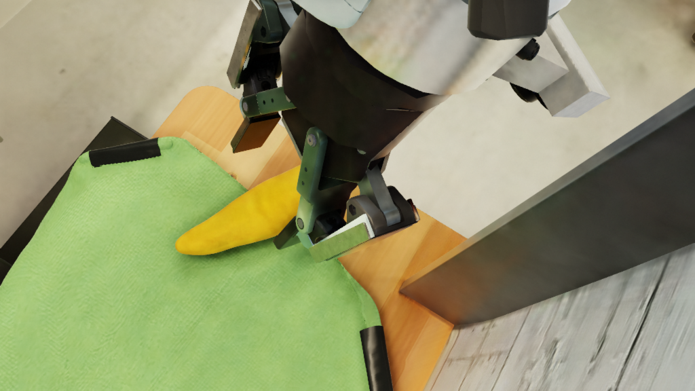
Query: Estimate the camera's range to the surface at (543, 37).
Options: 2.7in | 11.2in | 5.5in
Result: 11.2in
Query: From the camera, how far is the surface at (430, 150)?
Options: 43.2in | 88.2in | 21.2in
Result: 43.2in
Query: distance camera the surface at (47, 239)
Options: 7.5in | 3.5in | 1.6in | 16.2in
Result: 16.2in
